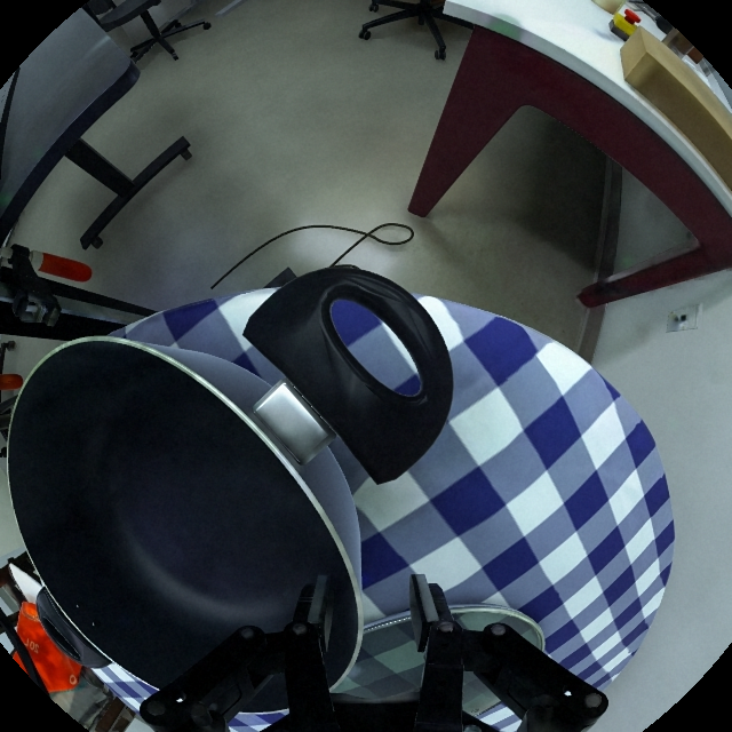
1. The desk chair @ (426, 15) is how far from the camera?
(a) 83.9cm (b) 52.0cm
(a)
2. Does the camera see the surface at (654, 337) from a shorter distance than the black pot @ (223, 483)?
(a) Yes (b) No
(b)
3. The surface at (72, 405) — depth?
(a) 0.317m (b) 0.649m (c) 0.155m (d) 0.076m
(c)
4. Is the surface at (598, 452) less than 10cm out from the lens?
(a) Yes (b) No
(b)
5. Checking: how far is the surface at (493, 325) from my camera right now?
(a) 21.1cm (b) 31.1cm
(a)
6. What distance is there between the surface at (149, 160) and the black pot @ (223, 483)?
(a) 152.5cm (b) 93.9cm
(a)
